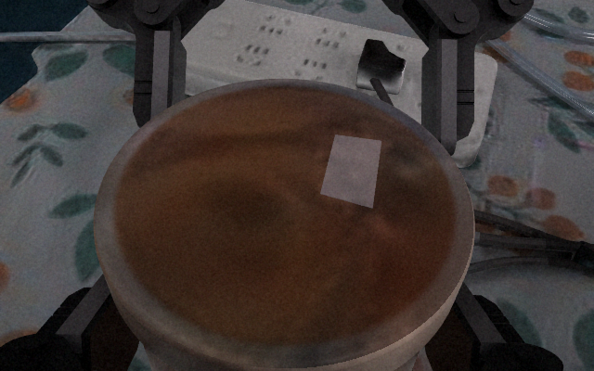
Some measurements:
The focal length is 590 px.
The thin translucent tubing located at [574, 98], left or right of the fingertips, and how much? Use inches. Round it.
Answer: 8 inches to the right
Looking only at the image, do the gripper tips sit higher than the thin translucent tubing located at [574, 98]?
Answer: no
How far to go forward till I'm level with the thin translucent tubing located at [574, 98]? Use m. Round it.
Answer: 0.26 meters
